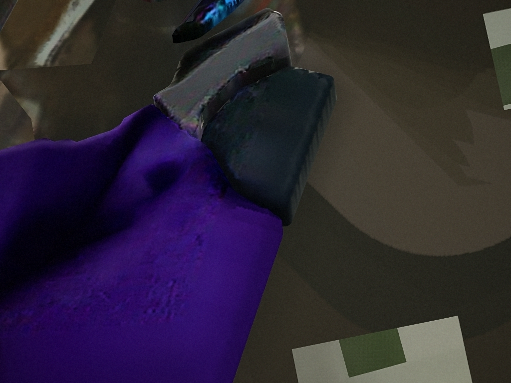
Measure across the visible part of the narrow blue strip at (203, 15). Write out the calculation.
Physical size ≈ 1.3 cm
Endpoints: (195, 4), (213, 27)
Size in the image = √((213 − 195)² + (27 − 4)²) = 29 px
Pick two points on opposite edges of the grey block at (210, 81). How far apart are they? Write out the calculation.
Physical size ≈ 6.0 cm
Endpoints: (167, 117), (283, 21)
Size in the image = √((283 − 167)² + (117 − 21)²) = 151 px
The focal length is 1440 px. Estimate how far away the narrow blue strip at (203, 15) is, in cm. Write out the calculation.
Distance = focal length × physical size / size in the image = 1440 × 1.3 / 29 = 64.6 cm
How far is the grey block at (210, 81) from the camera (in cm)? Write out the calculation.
Distance = focal length × physical size / size in the image = 1440 × 6.0 / 151 = 57.2 cm
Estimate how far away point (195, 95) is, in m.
0.575
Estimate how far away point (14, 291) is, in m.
0.566
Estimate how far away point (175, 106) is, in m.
0.573
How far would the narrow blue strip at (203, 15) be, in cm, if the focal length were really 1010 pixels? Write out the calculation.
Distance = focal length × physical size / size in the image = 1010 × 1.3 / 29 = 45.3 cm
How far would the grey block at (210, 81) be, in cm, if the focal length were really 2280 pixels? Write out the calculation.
Distance = focal length × physical size / size in the image = 2280 × 6.0 / 151 = 90.6 cm
